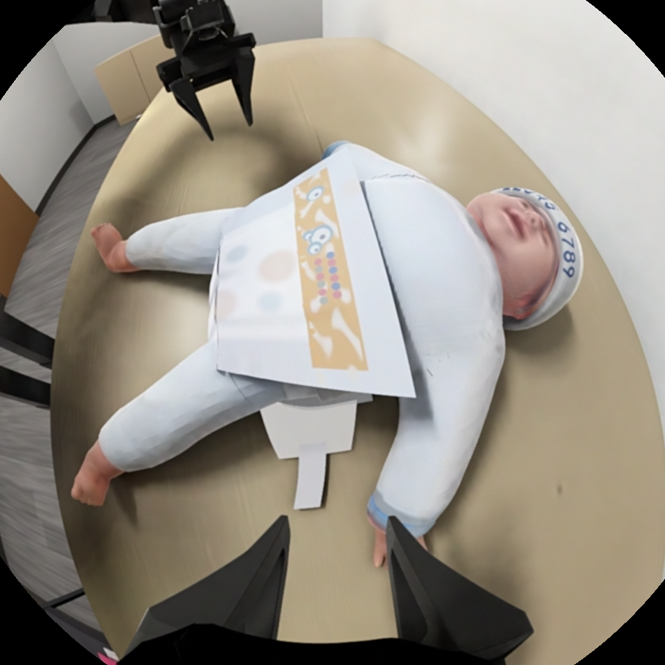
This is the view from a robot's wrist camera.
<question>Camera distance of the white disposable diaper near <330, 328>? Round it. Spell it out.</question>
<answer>six inches</answer>
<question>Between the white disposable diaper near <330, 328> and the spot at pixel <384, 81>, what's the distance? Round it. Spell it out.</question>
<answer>twenty-seven inches</answer>
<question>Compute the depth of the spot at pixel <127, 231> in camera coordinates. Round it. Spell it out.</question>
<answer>twelve inches</answer>
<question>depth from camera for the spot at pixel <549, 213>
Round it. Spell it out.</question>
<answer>six inches</answer>
